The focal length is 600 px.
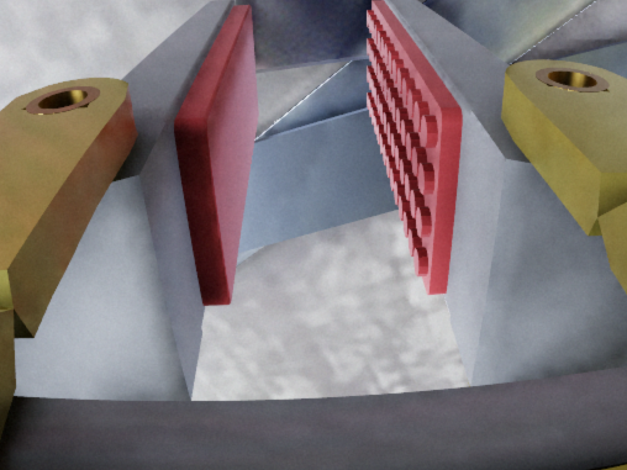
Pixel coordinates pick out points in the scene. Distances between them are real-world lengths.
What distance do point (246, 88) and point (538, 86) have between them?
2.18 inches

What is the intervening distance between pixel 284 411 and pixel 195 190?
0.036 metres

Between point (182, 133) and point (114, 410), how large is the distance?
34 millimetres

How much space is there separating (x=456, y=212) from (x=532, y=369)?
0.66 inches

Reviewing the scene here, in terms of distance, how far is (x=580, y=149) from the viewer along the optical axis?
0.103 ft

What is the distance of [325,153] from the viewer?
5.47 inches

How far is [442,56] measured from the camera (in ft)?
0.210

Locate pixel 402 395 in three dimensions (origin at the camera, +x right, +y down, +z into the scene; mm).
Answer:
(4, 7, 24)

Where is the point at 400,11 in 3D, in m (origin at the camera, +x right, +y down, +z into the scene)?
(0.013, -0.033, 0.085)

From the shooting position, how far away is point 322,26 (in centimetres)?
11.8

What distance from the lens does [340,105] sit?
0.134m

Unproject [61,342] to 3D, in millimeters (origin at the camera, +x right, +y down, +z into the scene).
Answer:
(-22, 9, 48)

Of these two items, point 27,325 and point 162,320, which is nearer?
point 27,325

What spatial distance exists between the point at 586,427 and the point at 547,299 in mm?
27

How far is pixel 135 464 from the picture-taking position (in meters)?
0.021

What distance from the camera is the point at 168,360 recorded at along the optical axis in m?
0.050

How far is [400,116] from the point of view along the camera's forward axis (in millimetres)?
70

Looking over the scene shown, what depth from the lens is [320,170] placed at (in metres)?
0.142
